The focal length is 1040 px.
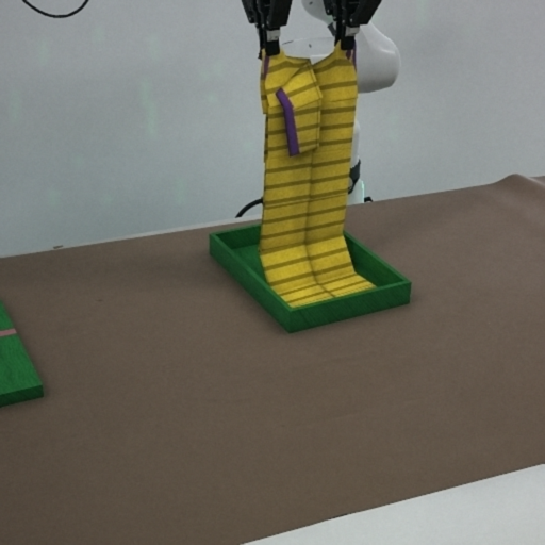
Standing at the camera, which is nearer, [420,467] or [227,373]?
[420,467]

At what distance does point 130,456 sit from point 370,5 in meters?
0.714

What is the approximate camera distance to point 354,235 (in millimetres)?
1856

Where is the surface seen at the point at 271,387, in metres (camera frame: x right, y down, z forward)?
(-0.001, 0.159, 1.424)

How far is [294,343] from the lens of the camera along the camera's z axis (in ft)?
5.015

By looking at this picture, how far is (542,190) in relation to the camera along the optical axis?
203.6 centimetres

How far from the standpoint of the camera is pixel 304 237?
1.664 m

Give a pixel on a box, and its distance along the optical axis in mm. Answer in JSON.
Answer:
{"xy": [242, 256], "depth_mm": 1767}

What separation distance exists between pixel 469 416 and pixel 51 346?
604mm

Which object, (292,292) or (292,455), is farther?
(292,292)

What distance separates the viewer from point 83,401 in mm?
1386

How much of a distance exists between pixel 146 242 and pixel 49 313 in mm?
281

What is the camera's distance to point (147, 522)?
117.8cm

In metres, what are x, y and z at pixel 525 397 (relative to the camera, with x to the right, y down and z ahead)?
(0.345, 0.171, 1.415)

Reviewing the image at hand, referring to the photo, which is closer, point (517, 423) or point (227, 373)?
point (517, 423)

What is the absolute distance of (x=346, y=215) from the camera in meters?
1.933

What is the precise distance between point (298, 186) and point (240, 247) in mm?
228

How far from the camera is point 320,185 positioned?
5.371 feet
